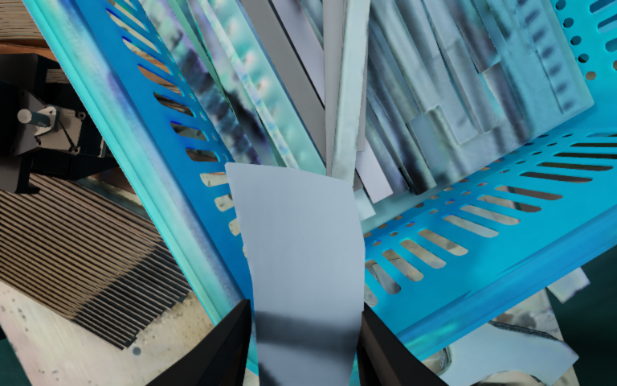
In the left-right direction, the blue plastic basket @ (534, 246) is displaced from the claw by 135 mm to the right.
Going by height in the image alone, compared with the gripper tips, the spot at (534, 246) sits higher.
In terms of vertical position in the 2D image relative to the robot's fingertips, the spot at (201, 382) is further down.
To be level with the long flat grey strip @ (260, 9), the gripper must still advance 143 mm.
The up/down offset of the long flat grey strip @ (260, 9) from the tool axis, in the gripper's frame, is 129 mm up.
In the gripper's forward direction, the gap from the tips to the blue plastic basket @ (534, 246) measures 56 mm.
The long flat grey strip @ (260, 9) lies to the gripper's left.
